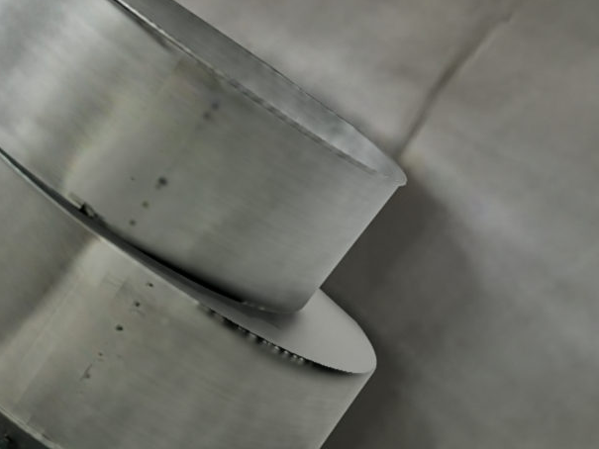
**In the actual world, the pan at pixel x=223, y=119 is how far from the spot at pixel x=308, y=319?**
Best guess: 149 mm.

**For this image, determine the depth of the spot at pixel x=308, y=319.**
Its depth is about 576 mm.

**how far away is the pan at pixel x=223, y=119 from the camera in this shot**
464 mm.

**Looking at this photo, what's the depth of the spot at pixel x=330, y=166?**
Close to 491 mm.

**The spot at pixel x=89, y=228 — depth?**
464 mm from the camera.

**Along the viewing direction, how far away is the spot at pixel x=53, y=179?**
467 mm or so.

